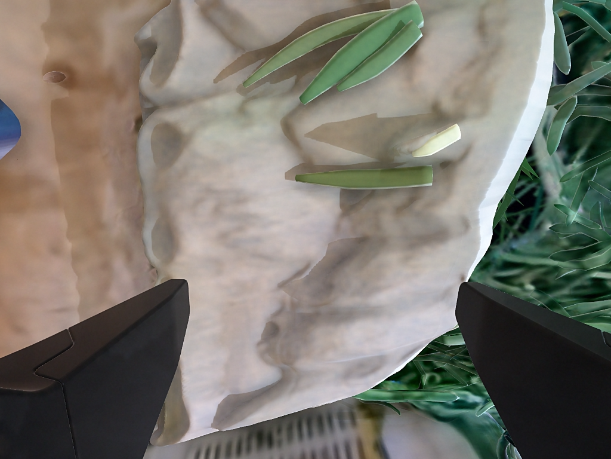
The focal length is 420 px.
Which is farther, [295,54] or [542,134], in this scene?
[542,134]

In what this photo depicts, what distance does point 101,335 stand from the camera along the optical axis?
7.0 cm

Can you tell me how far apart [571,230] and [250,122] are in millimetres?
261

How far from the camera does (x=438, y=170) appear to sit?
0.479ft

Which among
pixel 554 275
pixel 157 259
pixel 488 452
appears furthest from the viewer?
pixel 488 452

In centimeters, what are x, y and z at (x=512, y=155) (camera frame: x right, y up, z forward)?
(7.8, 2.8, 15.9)

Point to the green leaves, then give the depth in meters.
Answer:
(603,110), 0.271 meters

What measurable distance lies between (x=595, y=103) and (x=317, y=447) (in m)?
0.36

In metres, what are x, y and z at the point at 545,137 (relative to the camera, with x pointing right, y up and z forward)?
(0.170, 0.065, 0.300)

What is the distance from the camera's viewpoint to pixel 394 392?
0.39m

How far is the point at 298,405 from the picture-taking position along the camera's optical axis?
0.579 feet

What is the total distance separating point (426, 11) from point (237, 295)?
0.387ft

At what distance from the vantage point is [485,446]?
0.37 metres

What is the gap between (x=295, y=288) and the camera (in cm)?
16.3

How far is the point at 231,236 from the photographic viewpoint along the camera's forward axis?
0.477 ft

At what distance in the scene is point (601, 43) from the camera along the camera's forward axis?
0.881 ft

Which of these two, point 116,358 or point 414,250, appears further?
point 414,250

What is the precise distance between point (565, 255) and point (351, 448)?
25.2 cm
